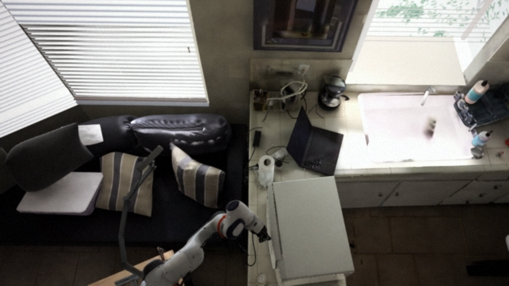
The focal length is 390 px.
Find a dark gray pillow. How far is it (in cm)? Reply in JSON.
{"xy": [39, 165], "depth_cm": 253.6}
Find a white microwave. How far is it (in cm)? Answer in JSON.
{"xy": [294, 241], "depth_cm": 203.9}
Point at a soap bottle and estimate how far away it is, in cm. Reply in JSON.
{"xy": [486, 136], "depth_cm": 251.9}
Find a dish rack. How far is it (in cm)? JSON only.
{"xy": [497, 108], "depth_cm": 269.9}
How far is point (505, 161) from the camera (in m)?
2.574
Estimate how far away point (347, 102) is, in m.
2.778
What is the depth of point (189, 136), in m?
2.806
